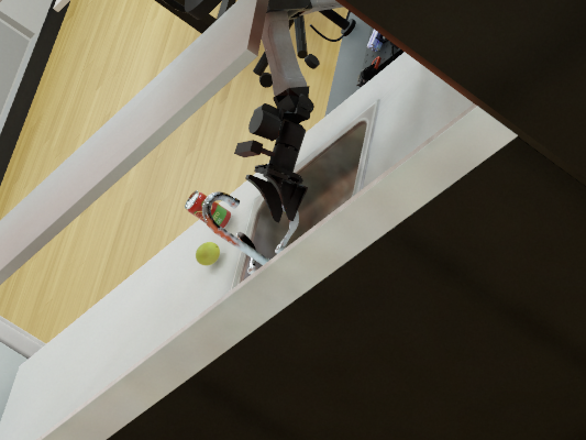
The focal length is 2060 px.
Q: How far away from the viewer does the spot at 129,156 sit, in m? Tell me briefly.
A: 4.18 m from the camera.
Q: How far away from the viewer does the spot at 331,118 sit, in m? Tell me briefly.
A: 4.83 m from the camera.
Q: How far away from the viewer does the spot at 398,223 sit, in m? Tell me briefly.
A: 4.20 m from the camera.
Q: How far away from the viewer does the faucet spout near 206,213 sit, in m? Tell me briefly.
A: 4.44 m from the camera.
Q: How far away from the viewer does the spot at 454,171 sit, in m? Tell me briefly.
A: 4.06 m from the camera.
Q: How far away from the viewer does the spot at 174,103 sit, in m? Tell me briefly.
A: 4.11 m from the camera.
